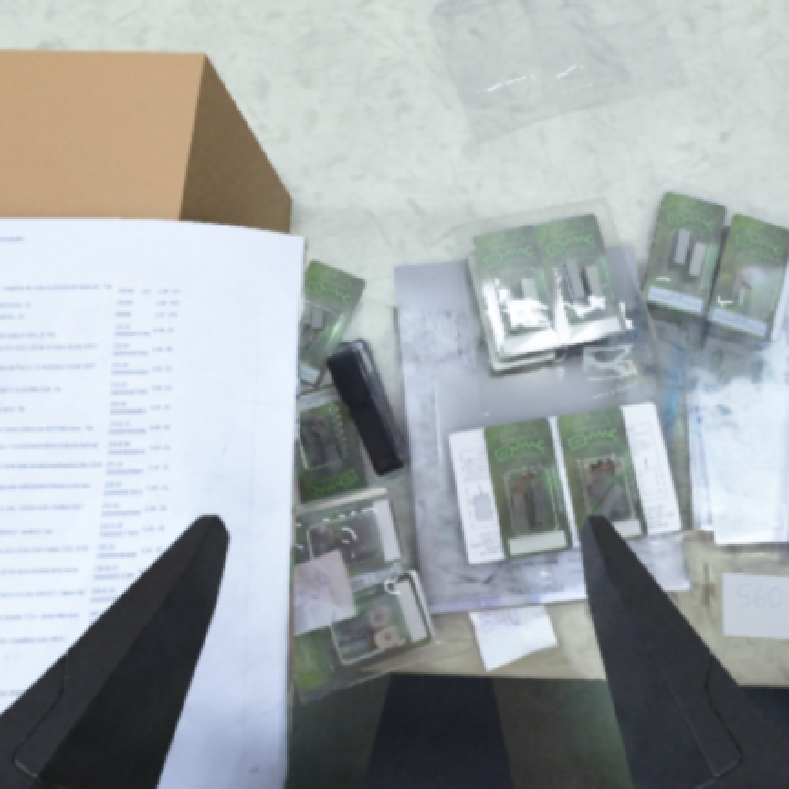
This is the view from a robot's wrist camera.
- Does the green blister cards near (576, 289) lie left or right of the jaws? Reply in plain English.
- Right!
- Lateral offset, tool tip to the green blister card near (519, 517), in cm? Reply in plain English.
- Roughly 6.8 cm right.
- Euclidean distance, fingertips → the surface at (740, 525), in cm? Reply in plain English.
- Estimated at 37.6 cm.
- Check the distance from my fingertips to the surface at (168, 209). (in cm) Reply in plain English.
- I estimate 24.5 cm.
- Figure out the distance from the fingertips to the surface at (364, 265). (in cm) Reply in plain English.
- Close to 34.6 cm.
